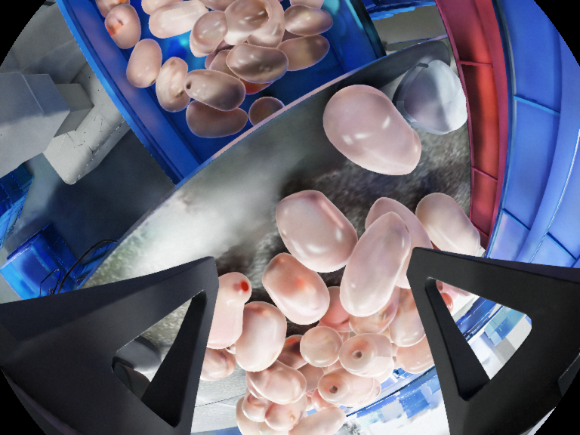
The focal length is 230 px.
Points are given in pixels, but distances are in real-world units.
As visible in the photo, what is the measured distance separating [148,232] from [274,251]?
15.8 cm

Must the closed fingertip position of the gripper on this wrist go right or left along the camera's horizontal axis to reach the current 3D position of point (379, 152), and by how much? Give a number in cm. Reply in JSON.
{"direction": "right", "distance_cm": 6.6}

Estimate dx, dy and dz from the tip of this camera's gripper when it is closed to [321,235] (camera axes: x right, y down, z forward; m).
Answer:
(0.018, -0.003, 0.120)

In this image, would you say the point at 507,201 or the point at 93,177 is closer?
the point at 507,201

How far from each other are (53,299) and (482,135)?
413 millimetres

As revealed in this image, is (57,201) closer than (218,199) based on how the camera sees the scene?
No

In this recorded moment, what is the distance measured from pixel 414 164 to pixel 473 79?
176 millimetres

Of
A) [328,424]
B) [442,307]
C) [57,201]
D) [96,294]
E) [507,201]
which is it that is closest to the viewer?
[96,294]

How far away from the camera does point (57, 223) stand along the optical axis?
2.547 ft

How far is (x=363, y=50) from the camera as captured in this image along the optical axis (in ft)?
1.14

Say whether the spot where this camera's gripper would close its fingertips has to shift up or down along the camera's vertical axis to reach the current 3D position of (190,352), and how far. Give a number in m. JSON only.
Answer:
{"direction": "down", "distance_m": 0.023}

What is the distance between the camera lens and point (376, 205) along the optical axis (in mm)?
243

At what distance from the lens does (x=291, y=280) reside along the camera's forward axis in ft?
0.81

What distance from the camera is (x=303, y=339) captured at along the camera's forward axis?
0.29 metres

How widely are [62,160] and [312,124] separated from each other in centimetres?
90.0

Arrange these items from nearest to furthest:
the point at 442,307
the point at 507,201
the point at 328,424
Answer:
the point at 442,307, the point at 507,201, the point at 328,424

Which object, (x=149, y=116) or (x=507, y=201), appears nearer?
(x=507, y=201)

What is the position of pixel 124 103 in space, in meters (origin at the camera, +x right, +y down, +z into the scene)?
(-0.263, -0.181, 0.259)

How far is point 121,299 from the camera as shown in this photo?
0.03m

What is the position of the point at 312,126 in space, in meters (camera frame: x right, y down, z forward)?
(0.023, -0.093, 0.217)

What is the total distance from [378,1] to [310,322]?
0.62 m

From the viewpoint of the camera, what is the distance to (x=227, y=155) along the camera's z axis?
0.21 meters

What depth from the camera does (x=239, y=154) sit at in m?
0.21

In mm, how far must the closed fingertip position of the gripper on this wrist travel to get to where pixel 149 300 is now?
61

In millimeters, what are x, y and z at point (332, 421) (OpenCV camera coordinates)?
(76, 363, 279)

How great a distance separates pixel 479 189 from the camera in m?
0.30

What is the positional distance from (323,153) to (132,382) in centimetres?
42.1
